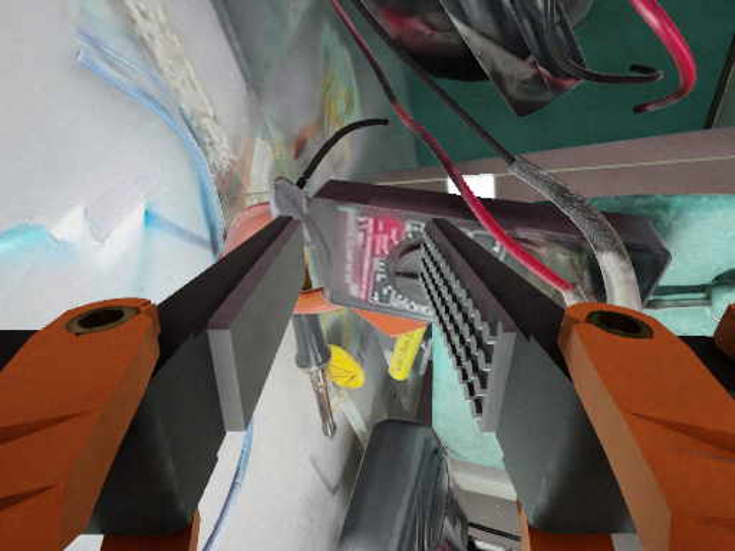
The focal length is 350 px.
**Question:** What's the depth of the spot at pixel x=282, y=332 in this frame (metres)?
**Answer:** about 0.079 m

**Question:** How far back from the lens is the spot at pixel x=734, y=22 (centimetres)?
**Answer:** about 43.3 cm

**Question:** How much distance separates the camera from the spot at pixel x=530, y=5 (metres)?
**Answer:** about 0.149 m

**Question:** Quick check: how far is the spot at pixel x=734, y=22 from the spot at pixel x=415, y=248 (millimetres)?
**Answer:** about 601 mm

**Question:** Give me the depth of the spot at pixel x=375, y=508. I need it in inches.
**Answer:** about 11.1 in

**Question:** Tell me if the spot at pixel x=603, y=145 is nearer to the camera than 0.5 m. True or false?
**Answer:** true

